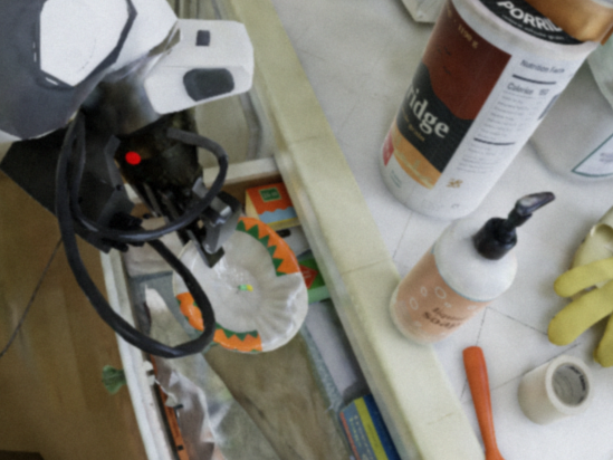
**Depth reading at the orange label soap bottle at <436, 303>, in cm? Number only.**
39.1

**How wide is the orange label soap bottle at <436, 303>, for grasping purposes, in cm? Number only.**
6.4

